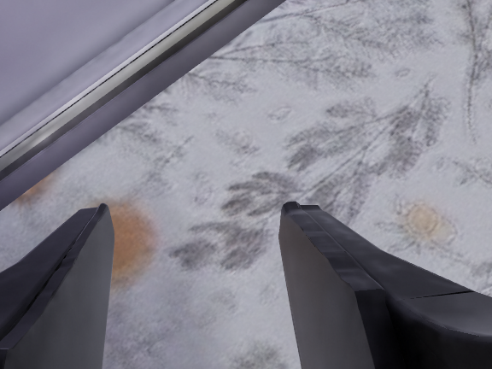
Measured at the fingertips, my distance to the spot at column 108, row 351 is 95 mm.
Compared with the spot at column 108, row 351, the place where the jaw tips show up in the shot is higher.
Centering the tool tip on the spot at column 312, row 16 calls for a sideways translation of 45 mm to the right.
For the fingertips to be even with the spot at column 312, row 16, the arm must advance 115 mm.
